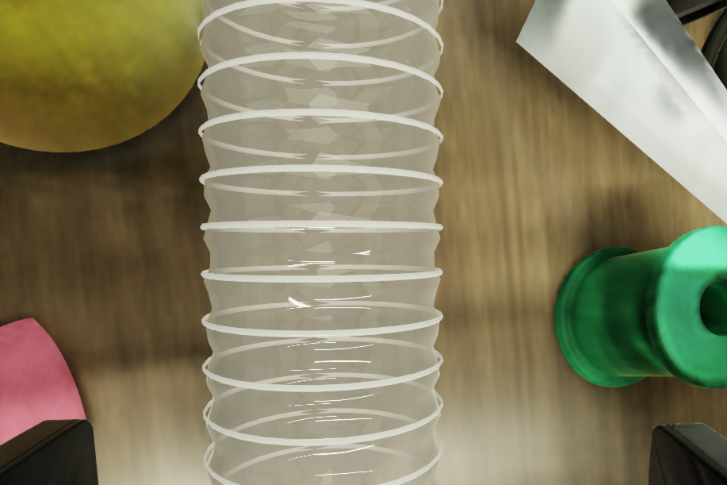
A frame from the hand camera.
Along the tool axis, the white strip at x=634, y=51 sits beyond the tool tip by 2 inches.
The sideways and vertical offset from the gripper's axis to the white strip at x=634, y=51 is 3 inches to the right and 3 inches up.
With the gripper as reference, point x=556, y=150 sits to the right.
